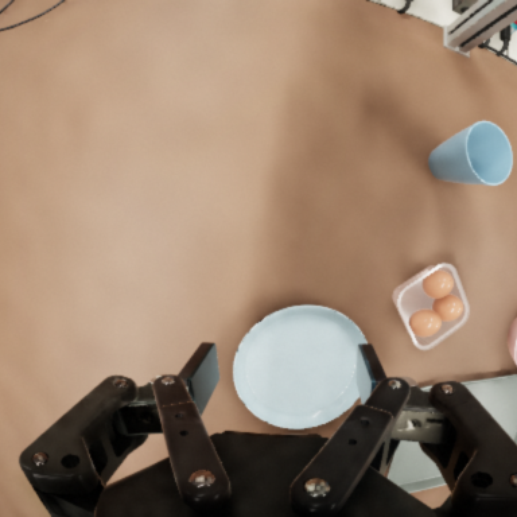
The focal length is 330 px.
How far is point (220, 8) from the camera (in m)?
0.366
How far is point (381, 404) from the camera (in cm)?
9.6
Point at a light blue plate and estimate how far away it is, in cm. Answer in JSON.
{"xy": [291, 350], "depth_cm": 43.0}
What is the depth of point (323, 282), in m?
0.437
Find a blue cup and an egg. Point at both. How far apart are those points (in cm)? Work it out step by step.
Blue cup: pixel (479, 158), depth ~ 39.8 cm
Egg: pixel (434, 283), depth ~ 41.8 cm
Difference in the image plane ~ 18.7 cm
Depth difference = 41.8 - 39.8 = 2.0 cm
Distance = sqrt(difference in the image plane**2 + depth difference**2) = sqrt(18.7**2 + 2.0**2) = 18.8 cm
